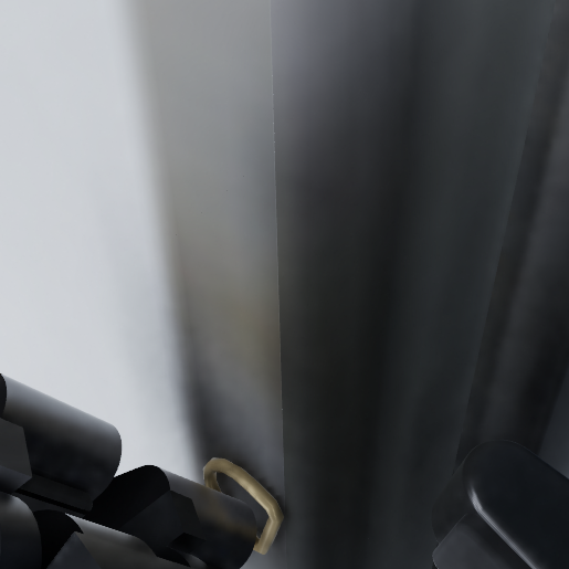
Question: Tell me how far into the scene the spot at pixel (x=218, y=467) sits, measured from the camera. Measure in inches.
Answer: I'd estimate 5.2 inches.

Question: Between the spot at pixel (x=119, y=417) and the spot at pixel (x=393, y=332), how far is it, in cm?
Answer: approx 8.7 centimeters

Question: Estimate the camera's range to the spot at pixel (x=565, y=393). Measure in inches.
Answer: Looks like 5.2 inches.

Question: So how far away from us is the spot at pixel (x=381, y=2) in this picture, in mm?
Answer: About 65 millimeters.

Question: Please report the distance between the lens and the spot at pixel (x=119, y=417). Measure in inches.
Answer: 6.5 inches.

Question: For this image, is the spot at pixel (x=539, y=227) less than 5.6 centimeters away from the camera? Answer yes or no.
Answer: no

